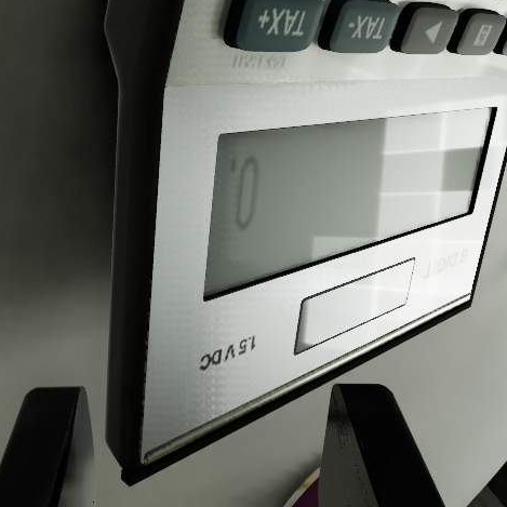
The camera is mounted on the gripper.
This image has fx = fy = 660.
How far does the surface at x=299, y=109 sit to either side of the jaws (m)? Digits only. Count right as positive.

+0.013

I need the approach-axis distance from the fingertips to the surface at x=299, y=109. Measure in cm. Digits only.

2.5

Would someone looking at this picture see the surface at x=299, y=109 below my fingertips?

no

